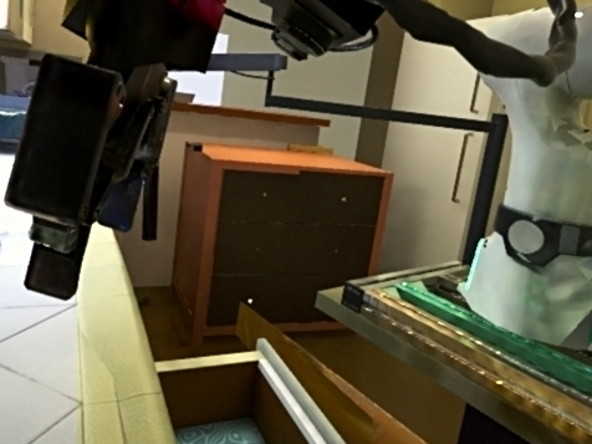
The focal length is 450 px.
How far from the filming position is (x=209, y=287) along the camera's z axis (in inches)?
79.06

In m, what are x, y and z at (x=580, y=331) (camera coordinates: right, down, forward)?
(0.309, 0.115, 0.571)

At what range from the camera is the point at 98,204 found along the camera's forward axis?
0.580ft

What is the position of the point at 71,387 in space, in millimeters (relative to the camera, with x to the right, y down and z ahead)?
(-168, 117, 322)

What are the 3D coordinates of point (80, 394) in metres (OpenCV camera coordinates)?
(-0.158, 0.120, 0.317)

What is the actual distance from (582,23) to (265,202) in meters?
1.55

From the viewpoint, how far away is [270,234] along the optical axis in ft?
6.71

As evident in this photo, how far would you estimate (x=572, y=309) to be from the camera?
0.57m

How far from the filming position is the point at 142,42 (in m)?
0.17

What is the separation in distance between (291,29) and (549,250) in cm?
48.9

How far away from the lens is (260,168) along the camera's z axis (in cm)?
192.8

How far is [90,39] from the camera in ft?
0.56

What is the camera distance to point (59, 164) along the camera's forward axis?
0.15 metres

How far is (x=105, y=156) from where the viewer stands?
0.18 m
